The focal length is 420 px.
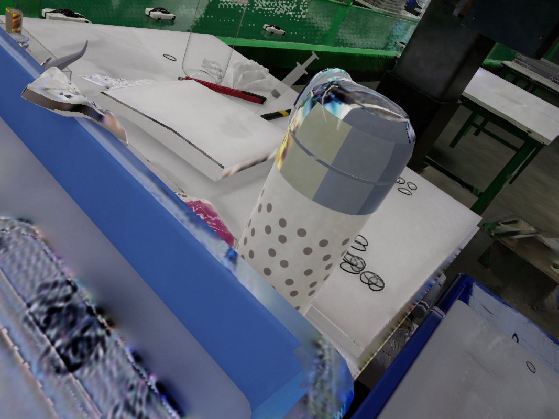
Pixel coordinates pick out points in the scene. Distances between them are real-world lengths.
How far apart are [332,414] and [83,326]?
0.436 feet

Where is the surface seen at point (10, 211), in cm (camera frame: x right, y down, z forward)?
(-16.8, 0.1, 25.6)

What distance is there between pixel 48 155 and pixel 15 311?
0.13 m

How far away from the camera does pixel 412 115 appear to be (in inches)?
34.11

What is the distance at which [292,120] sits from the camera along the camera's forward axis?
226 mm

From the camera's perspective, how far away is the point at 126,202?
0.26 meters

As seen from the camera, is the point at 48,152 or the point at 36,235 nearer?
the point at 36,235

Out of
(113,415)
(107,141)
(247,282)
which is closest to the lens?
(113,415)

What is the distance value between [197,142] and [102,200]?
146 mm

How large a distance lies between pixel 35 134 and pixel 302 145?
8.26 inches

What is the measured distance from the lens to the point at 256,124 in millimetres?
480

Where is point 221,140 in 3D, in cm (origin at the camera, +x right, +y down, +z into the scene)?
(-5.8, -6.9, 41.8)

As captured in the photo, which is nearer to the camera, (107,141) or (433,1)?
(107,141)

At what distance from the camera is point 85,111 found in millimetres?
276

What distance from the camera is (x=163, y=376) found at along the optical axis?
0.21m

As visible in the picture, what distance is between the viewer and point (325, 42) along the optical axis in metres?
1.34

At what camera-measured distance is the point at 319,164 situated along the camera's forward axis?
0.21 metres
